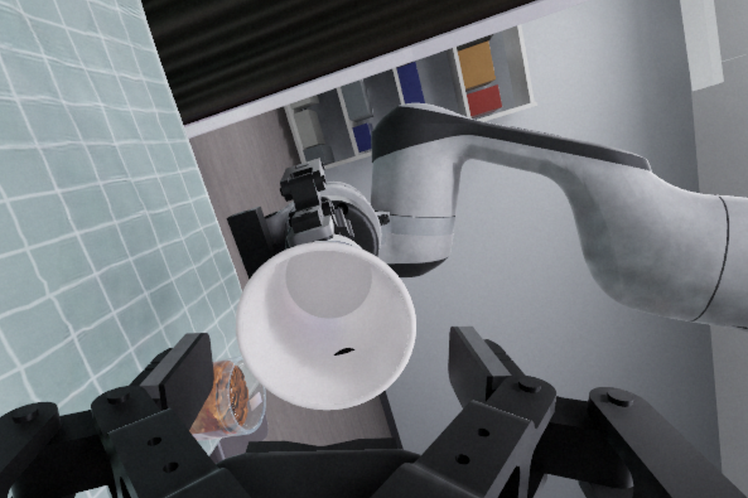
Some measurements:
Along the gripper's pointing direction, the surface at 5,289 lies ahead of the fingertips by 14.2 centimetres.
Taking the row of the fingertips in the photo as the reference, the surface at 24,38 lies above it.
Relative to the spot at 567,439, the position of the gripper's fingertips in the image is higher.
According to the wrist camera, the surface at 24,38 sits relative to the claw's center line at 17.0 centimetres up.
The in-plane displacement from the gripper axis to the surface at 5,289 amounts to 23.7 centimetres left and 2.2 centimetres down.
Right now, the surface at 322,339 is 7.2 centimetres from the gripper tips.
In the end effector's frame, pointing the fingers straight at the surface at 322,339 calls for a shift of 0.6 centimetres left and 2.8 centimetres down.
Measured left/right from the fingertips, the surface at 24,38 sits 27.0 centimetres left.
